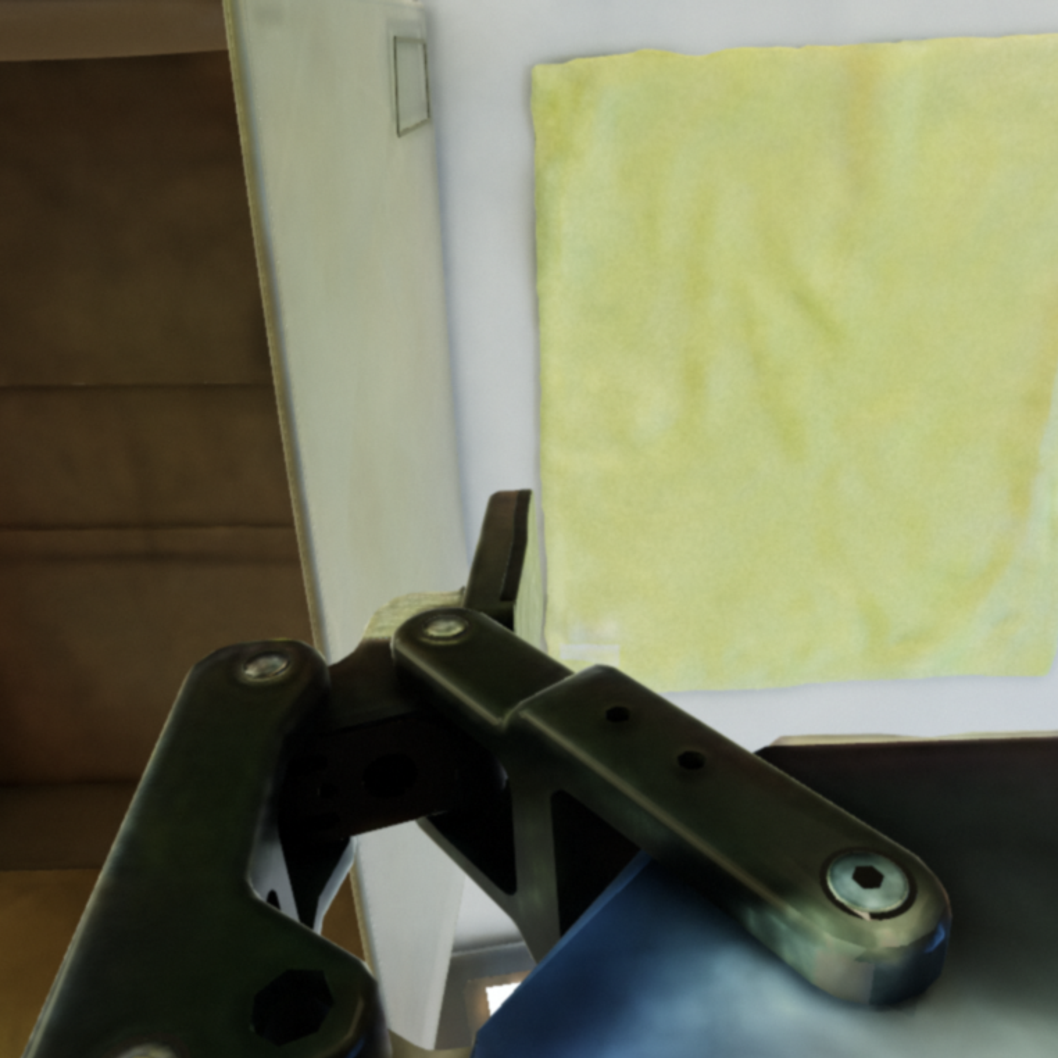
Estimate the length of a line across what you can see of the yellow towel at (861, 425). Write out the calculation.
Physical span ~ 35.8 cm
Edge pixels: (852, 44), (868, 680)
Apparent span = sqrt((868 - 852)**2 + (680 - 44)**2) = 636 px
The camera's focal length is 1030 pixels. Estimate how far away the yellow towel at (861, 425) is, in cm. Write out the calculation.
Depth = focal length * physical span / apparent span = 1030 * 35.8 / 636 = 58.0 cm
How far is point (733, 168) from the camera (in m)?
0.515
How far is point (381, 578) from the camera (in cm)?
42.5
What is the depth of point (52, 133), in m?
0.499
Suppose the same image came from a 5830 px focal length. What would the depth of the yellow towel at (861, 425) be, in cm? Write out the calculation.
Depth = focal length * physical span / apparent span = 5830 * 35.8 / 636 = 328.2 cm
